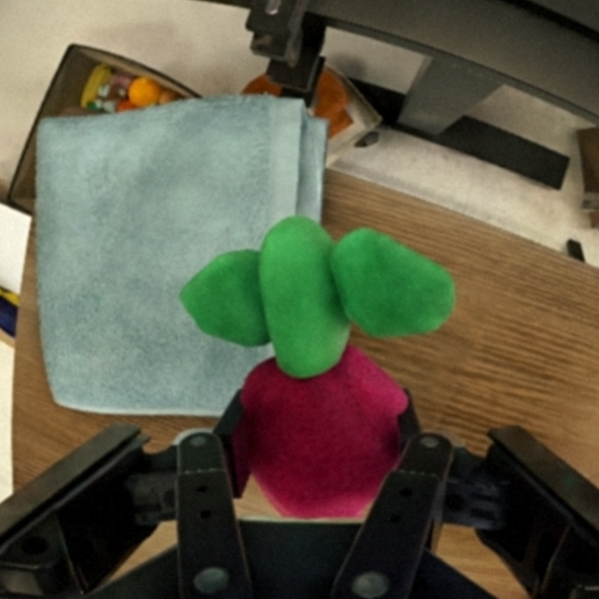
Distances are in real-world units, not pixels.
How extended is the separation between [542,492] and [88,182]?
0.25 meters

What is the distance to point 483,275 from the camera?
0.26m

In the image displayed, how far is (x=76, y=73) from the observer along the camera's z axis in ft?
2.37

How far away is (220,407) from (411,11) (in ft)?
0.75

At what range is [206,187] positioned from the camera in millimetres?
246

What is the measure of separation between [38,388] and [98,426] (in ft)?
0.16

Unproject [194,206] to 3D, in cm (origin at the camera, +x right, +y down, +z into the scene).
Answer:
(-5.4, -4.7, 25.0)

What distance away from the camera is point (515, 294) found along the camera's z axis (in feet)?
0.86

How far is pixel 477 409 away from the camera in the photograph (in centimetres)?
27.8

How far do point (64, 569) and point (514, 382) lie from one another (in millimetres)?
259

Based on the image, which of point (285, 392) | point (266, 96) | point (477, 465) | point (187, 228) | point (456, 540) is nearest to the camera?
point (477, 465)

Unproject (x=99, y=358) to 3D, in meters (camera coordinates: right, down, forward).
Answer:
(-0.113, 0.032, 0.266)

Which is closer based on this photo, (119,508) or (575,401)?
(119,508)

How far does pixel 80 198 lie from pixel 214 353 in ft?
0.37

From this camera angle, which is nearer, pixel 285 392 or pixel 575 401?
pixel 285 392

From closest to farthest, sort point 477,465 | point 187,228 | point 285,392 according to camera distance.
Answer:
point 477,465
point 285,392
point 187,228

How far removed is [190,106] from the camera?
0.773 feet

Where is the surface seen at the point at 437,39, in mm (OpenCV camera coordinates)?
(62, -125, 211)

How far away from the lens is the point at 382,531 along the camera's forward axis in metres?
0.08

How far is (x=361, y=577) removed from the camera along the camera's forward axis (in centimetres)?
7.0

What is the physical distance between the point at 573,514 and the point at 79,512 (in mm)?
108

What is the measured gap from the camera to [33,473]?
12.58 inches

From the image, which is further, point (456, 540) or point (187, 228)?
point (456, 540)
